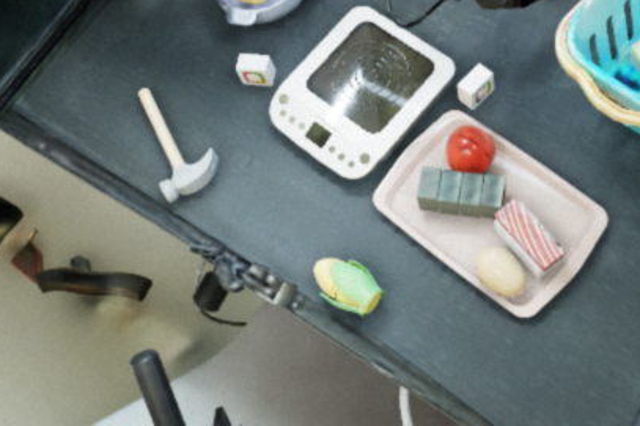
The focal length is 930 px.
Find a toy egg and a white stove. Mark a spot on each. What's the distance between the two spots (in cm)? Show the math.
Toy egg: pixel (496, 269), depth ~ 92.9 cm
White stove: pixel (359, 60), depth ~ 107.1 cm
Difference in the image plane ~ 26.1 cm
Depth difference = 107.1 - 92.9 = 14.2 cm
Straight-line distance = sqrt(difference in the image plane**2 + depth difference**2) = sqrt(26.1**2 + 14.2**2) = 29.7 cm
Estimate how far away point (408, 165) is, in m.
1.029
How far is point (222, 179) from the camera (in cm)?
107.1
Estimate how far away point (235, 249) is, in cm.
103.0
